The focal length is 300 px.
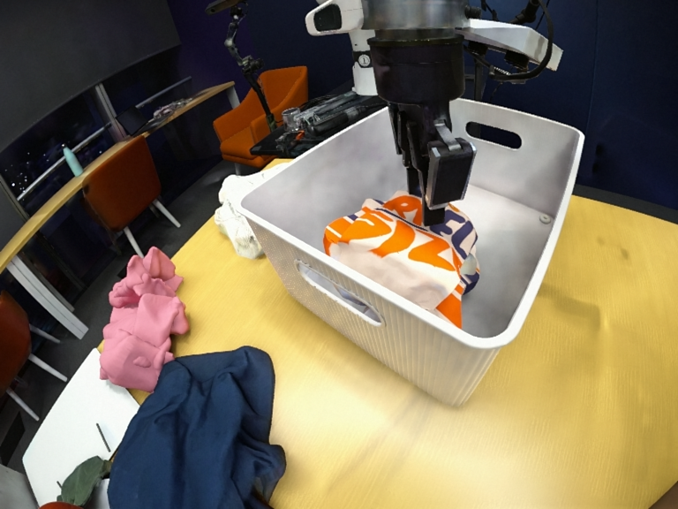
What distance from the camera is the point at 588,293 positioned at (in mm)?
310

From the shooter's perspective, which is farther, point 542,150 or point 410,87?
point 542,150

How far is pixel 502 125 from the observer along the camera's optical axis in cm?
39.6

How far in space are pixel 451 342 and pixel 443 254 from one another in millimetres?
94

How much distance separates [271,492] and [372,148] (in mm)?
460

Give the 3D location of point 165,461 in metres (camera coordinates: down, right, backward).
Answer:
(0.200, -0.168, -0.212)

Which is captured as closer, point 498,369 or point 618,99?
point 498,369

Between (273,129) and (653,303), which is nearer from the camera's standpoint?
(653,303)

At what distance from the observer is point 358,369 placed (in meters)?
0.322

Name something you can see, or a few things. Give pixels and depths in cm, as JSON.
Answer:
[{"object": "chair", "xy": [14, 335], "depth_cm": 89.2}, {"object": "pink cloth", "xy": [148, 304], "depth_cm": 36.7}]

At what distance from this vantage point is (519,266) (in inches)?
14.43

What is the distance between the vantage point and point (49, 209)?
1.178 metres

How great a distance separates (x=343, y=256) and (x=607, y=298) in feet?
1.198

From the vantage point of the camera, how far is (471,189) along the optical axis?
502 millimetres

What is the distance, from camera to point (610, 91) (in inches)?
41.11

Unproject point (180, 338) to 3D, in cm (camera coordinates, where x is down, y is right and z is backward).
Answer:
(12.4, -23.5, -39.8)

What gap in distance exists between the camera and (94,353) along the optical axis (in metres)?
0.395

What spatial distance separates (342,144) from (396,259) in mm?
214
